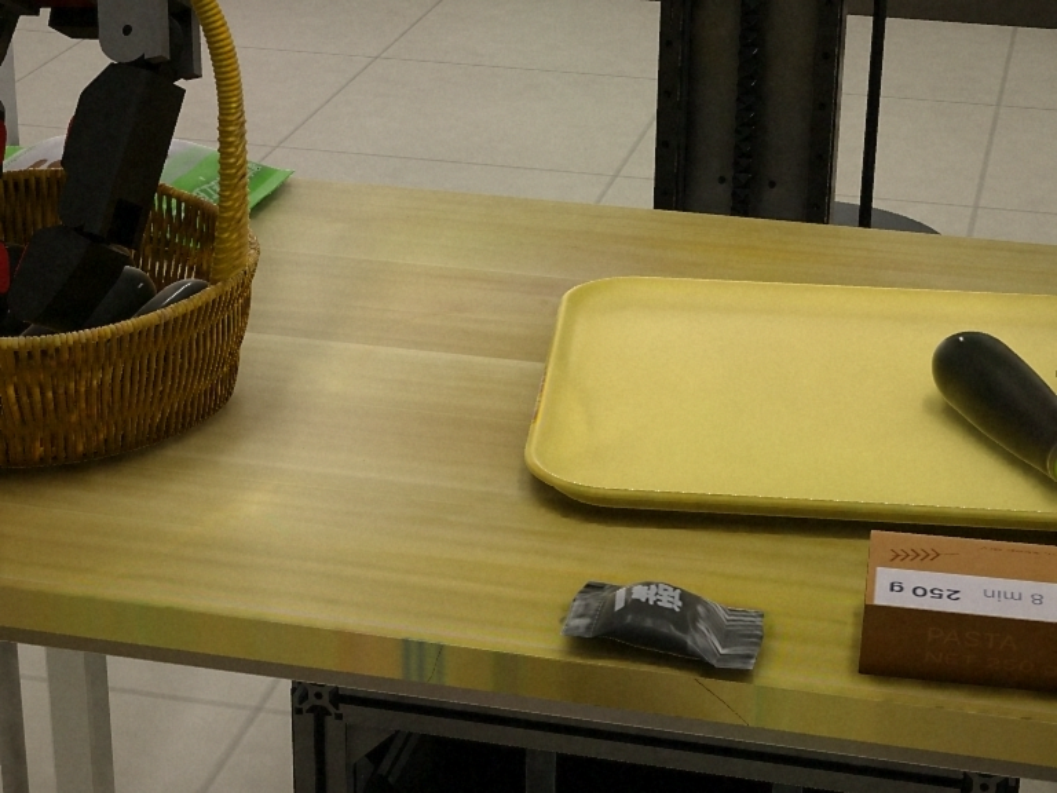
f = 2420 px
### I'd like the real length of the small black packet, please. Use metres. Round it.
Roughly 0.09 m at its longest.

